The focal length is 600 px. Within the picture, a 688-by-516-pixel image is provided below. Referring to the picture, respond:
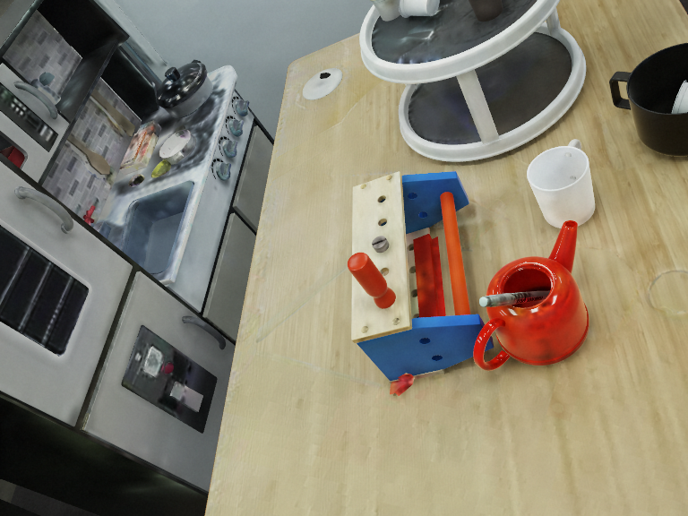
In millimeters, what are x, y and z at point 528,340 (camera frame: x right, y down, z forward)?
(199, 89, 643)

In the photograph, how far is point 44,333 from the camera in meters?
0.812

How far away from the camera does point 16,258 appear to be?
0.799m

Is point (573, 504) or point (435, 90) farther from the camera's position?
point (435, 90)

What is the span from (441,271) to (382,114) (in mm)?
399

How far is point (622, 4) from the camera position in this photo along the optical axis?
0.977 meters

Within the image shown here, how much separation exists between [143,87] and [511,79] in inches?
35.50

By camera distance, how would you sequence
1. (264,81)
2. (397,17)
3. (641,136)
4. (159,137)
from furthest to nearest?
1. (264,81)
2. (159,137)
3. (397,17)
4. (641,136)

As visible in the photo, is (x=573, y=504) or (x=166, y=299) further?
(x=166, y=299)

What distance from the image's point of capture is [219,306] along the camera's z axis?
3.909ft

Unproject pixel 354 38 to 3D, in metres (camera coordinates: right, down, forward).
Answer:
(0.022, -0.477, 1.301)

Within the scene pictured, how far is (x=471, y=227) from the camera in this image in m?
0.845

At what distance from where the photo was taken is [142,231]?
1.274 meters

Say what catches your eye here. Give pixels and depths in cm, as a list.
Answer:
- red toy peg (375, 285): 64.3 cm
- slender grey cylinder (520, 296): 64.3 cm
- white mug (557, 170): 77.7 cm
- red teapot (564, 309): 62.5 cm

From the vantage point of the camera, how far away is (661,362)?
62.5 centimetres

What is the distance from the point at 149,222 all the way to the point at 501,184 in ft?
2.576

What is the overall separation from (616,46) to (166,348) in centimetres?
87.6

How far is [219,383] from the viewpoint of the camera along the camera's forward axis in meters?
1.119
